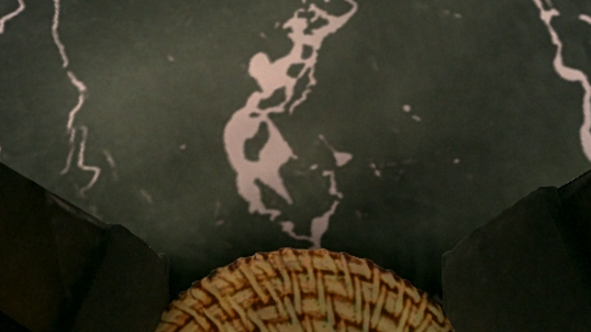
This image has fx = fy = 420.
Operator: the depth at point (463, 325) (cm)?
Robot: About 8.9 cm from the camera.
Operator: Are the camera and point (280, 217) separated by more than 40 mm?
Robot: yes
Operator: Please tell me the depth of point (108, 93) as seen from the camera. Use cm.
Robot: The depth is 11.4 cm.
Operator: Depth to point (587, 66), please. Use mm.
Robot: It's about 117 mm away.
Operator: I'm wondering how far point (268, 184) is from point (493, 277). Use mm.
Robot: Around 58 mm.
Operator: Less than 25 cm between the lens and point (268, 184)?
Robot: yes
